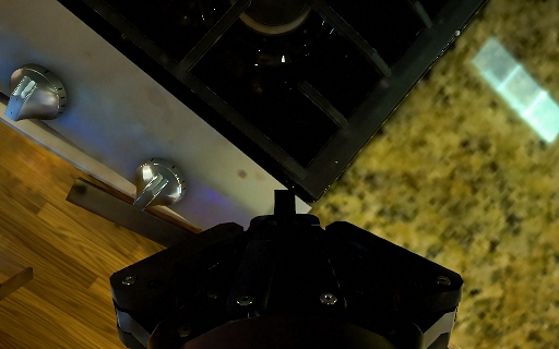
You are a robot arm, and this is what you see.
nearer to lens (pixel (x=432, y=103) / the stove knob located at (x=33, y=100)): stove knob located at (x=33, y=100)
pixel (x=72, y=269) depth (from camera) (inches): 48.5
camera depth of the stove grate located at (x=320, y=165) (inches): 13.2
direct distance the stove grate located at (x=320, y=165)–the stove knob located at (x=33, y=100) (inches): 9.7
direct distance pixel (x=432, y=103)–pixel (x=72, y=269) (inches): 50.6
